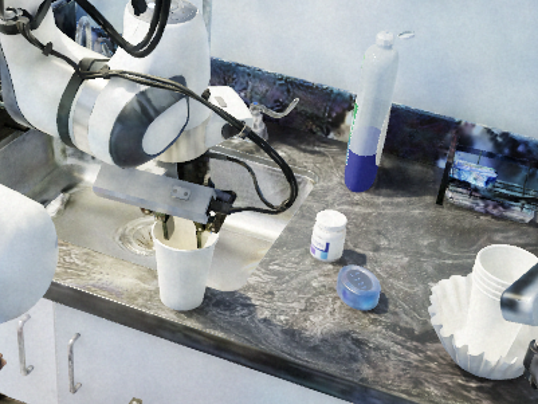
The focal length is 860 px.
distance camera the dish soap bottle located at (379, 65)
(in feet)
4.4
Does the dish soap bottle located at (379, 65) measure less than 0.08 ft from side to side? Write 1 for yes and 0 for no.
0
I'm curious how long the dish soap bottle located at (379, 65) is. (in feet)
0.8
